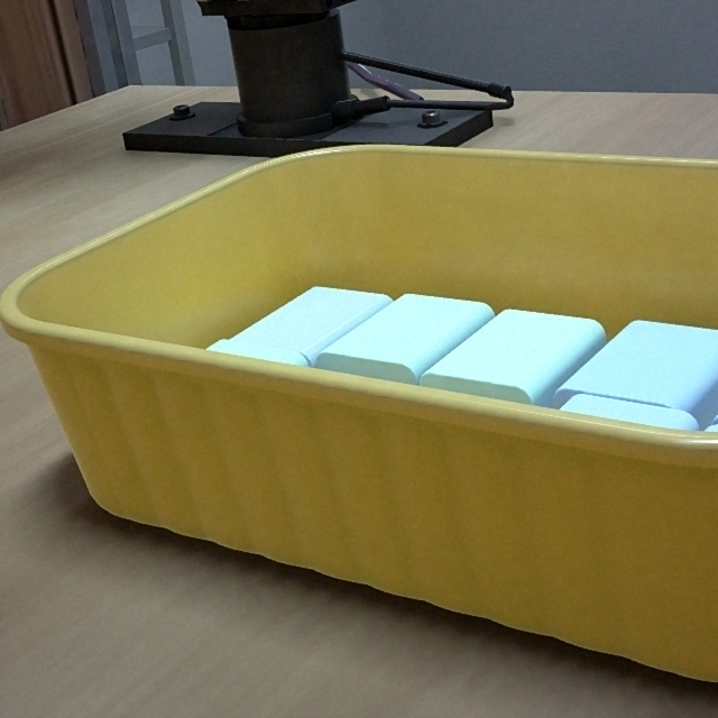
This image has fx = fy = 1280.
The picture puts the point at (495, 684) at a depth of 27.0 cm.
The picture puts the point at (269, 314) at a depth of 41.5 cm.
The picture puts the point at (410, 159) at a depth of 42.7 cm.
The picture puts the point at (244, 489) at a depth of 31.0 cm.
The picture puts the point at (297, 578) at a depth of 31.7 cm.
